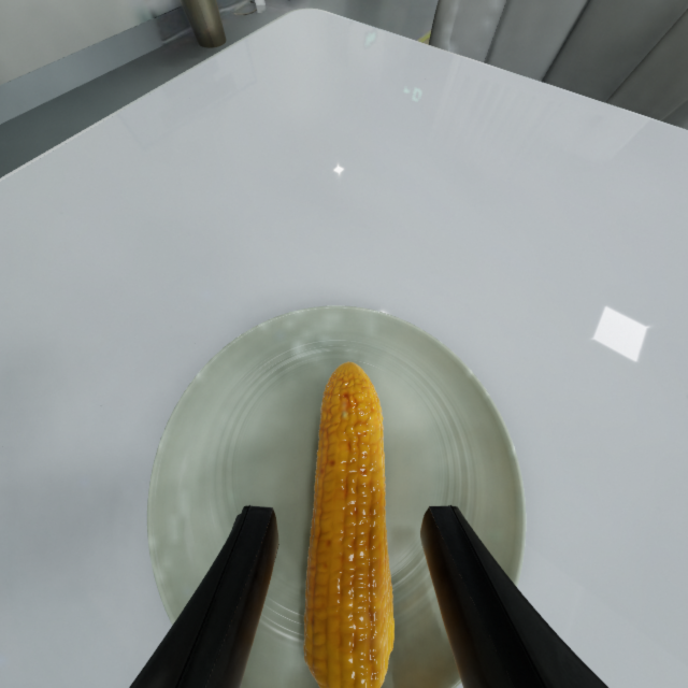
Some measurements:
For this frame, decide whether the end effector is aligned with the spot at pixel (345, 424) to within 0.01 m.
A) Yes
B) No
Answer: B)
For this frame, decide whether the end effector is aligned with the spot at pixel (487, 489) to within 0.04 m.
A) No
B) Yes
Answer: A)
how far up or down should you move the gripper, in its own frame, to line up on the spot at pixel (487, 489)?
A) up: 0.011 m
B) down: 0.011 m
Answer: B)
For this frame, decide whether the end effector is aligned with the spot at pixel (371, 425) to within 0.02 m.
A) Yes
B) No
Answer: B)
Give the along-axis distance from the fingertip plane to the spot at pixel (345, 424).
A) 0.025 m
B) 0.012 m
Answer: A)
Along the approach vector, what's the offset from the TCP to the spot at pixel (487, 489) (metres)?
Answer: 0.024 m
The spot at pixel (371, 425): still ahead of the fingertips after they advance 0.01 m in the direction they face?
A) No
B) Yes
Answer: B)
